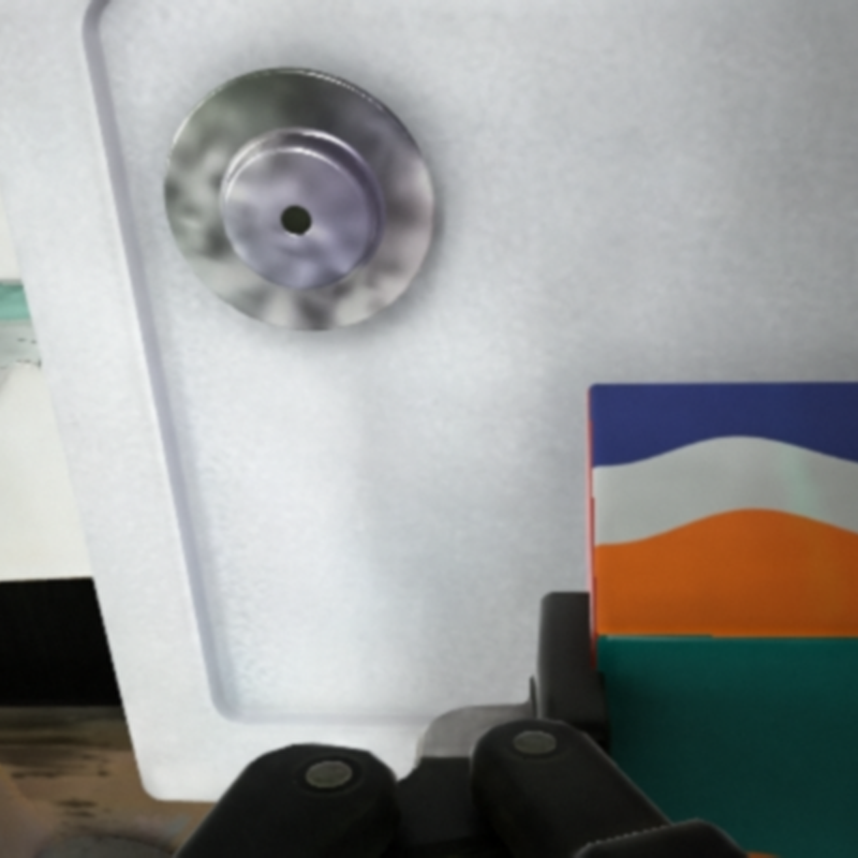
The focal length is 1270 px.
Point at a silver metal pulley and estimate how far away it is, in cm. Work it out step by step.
Pixel: (318, 249)
Endpoints: (165, 199), (434, 199)
Apparent size = 434 − 165 = 269 px
True size ≈ 4.4 cm
Depth = focal length × true size / apparent size = 1270 × 4.4 / 269 = 20.8 cm
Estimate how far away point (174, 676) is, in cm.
26.7
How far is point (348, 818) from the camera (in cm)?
10.5
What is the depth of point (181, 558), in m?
0.252
